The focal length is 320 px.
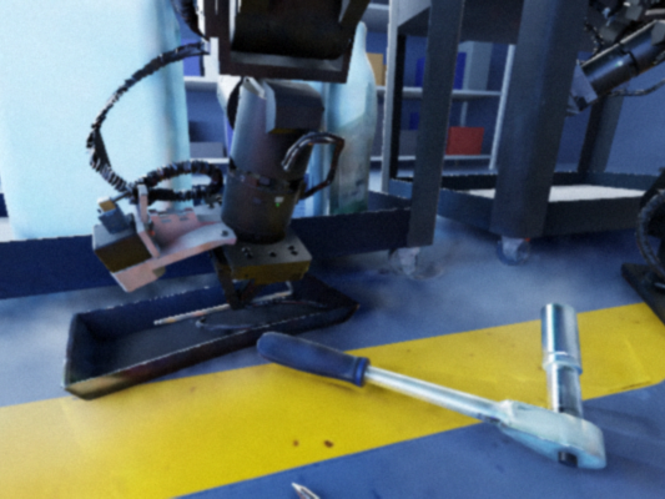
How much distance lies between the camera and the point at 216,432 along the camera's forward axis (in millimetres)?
216

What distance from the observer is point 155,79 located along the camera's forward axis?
0.925ft

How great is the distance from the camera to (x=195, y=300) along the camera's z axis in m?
0.347

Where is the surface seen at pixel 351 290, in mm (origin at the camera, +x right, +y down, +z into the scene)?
(24, 55, 443)

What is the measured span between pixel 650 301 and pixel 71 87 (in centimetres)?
64.9

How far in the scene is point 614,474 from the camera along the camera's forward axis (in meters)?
0.206

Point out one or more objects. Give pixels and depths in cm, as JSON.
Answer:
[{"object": "ratchet", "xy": [560, 422], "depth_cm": 19.6}]

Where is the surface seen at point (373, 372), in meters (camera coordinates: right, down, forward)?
(0.030, 0.094, 0.250)

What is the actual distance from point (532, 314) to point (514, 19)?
652mm

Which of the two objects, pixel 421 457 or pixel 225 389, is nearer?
pixel 421 457

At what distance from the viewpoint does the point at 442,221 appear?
2.825 feet

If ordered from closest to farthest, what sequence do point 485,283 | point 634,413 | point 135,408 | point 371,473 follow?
1. point 371,473
2. point 135,408
3. point 634,413
4. point 485,283

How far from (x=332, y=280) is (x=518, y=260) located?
0.986ft

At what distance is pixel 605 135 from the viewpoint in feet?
3.457

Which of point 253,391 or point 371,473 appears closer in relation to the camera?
point 371,473

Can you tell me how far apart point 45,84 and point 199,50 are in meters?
0.131

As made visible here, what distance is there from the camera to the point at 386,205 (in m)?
0.568

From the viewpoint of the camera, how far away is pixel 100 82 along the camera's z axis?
0.266 meters
